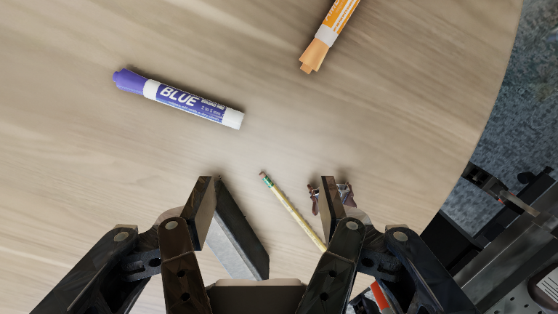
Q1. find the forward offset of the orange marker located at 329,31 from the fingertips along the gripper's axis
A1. around 10.8 centimeters

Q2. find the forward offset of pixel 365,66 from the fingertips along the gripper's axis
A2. around 12.4 centimeters

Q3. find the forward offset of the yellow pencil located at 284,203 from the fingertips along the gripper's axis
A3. around 9.9 centimeters

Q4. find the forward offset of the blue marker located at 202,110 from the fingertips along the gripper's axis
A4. around 9.8 centimeters

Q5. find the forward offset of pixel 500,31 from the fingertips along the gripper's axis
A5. around 13.1 centimeters

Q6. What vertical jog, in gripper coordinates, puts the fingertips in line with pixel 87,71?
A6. 4.7 centimeters up

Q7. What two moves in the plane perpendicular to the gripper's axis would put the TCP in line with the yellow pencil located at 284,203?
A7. 1.3 centimeters right, then 9.5 centimeters down

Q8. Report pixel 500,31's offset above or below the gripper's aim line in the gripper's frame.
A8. 8.0 centimeters up

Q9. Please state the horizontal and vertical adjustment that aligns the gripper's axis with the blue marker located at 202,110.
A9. 6.4 centimeters left, then 1.5 centimeters up

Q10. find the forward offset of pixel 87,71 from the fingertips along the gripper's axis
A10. around 11.5 centimeters

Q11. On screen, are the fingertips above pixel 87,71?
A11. no

